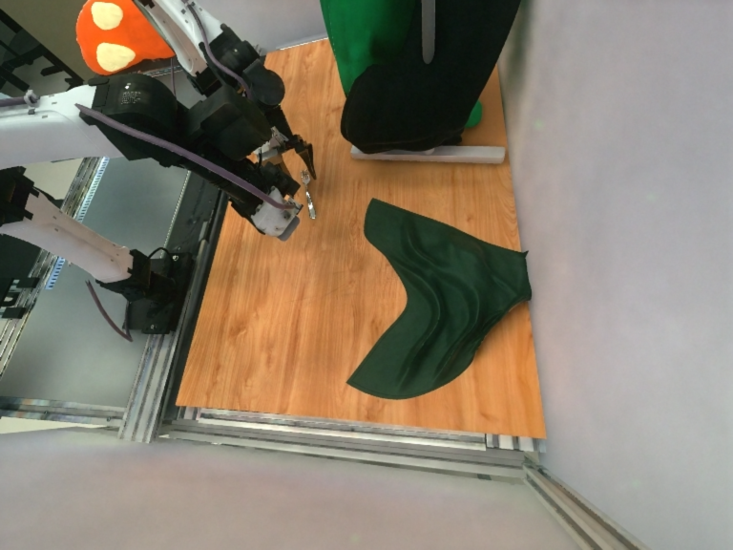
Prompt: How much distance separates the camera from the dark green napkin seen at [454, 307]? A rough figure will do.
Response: 56 centimeters

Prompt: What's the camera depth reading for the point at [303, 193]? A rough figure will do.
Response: 75 centimeters

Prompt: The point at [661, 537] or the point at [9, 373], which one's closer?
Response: The point at [661, 537]

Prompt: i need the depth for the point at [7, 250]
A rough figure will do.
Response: 145 centimeters

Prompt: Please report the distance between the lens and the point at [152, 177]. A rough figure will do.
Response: 91 centimeters

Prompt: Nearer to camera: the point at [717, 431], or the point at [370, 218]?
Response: The point at [717, 431]

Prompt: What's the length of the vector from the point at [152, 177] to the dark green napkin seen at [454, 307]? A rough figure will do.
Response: 97 centimeters

